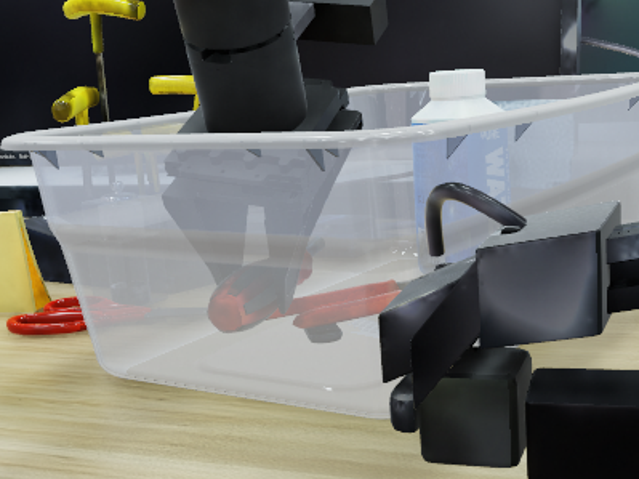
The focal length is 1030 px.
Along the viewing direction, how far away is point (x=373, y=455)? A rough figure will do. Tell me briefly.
The range from the camera to point (x=373, y=455) is 0.45 meters.

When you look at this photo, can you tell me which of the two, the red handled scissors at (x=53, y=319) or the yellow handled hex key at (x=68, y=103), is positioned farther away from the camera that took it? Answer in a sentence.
Of the two, the red handled scissors at (x=53, y=319) and the yellow handled hex key at (x=68, y=103), the farther is the yellow handled hex key.

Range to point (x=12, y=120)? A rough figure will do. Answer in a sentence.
Seen from the camera, point (x=12, y=120) lies at a depth of 1.13 meters.

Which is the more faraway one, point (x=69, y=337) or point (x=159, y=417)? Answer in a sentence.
Of point (x=69, y=337) and point (x=159, y=417), the more remote from the camera is point (x=69, y=337).

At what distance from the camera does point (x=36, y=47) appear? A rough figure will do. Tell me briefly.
In camera coordinates, point (x=36, y=47) has a depth of 1.12 meters.

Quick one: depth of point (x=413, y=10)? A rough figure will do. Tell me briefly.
Point (x=413, y=10) is at a depth of 0.93 meters.

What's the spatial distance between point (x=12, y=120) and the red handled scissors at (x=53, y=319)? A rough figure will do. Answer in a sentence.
The actual distance between point (x=12, y=120) and the red handled scissors at (x=53, y=319) is close to 0.47 meters.

